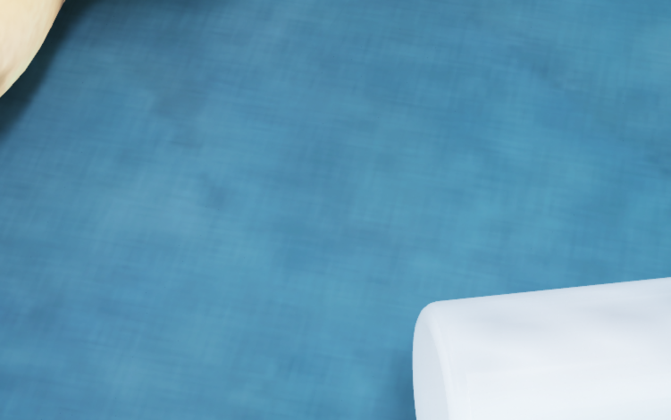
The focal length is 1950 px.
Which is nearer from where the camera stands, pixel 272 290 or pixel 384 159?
pixel 272 290

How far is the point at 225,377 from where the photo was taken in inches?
18.49

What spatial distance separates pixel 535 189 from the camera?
51.9 centimetres

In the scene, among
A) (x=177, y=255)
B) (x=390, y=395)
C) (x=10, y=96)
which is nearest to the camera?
(x=390, y=395)

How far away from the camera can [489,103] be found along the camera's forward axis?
21.41 inches

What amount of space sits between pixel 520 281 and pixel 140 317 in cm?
9.7

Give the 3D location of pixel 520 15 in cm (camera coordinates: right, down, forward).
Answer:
(5.4, -5.7, 57.2)

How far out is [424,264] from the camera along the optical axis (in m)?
0.499

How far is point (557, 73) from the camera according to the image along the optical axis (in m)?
0.554

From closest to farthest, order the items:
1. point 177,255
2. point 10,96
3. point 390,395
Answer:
point 390,395 < point 177,255 < point 10,96

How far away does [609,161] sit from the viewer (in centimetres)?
52.8

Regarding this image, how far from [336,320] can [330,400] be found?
1.02 inches

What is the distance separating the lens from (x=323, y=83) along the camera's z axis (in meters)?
0.548

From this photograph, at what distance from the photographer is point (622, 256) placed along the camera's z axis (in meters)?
0.503

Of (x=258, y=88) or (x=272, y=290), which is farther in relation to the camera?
(x=258, y=88)

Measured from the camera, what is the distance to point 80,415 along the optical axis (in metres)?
0.460

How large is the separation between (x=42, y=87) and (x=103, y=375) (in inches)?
4.25

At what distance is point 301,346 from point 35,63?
12.9cm

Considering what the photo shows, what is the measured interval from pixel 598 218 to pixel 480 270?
0.038 m

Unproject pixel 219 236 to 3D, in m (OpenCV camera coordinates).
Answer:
(-0.030, 0.007, 0.503)

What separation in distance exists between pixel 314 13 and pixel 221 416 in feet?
0.504

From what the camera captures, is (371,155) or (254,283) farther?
(371,155)

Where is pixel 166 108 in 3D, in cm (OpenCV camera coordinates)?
(-4.7, -2.8, 53.8)
